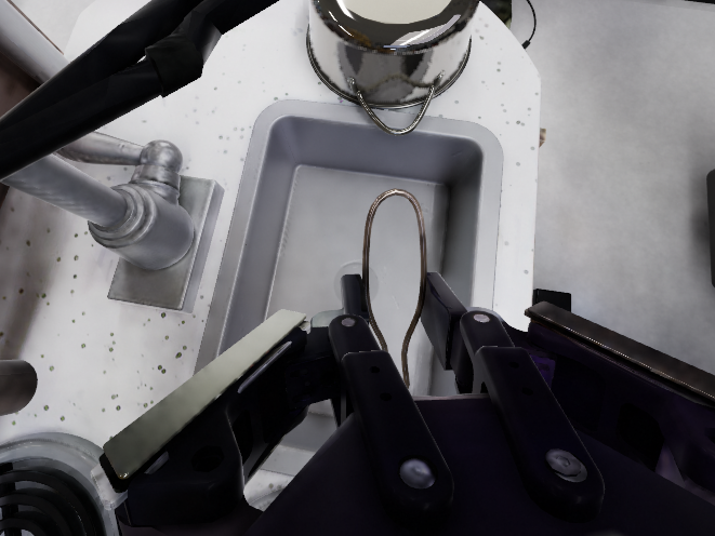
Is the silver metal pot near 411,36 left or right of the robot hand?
With respect to the fingers, the silver metal pot near 411,36 is located on the right.
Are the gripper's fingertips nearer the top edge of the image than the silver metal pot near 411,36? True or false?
False.
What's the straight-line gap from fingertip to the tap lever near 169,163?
The Euclidean distance from the gripper fingertips to the tap lever near 169,163 is 167 millimetres.
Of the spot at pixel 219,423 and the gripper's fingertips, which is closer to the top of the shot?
The gripper's fingertips are closer to the top edge than the spot at pixel 219,423.
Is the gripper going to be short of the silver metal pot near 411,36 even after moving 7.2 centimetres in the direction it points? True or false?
True.
